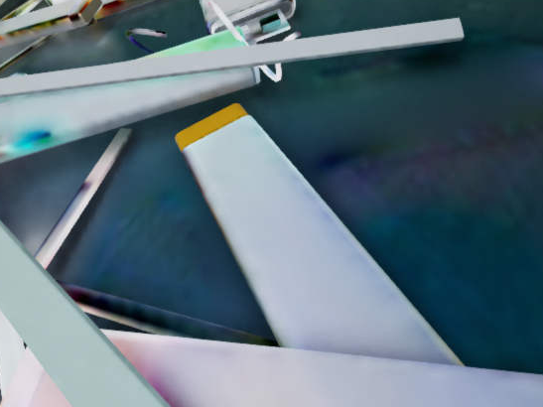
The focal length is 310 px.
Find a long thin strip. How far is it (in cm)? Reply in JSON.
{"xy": [74, 77], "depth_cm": 11.4}
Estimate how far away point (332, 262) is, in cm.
6.9
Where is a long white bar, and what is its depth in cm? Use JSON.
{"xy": [279, 262], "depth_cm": 7.2}
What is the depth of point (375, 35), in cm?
10.1
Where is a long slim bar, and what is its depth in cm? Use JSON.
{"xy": [32, 28], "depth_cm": 19.0}
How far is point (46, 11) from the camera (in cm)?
19.5
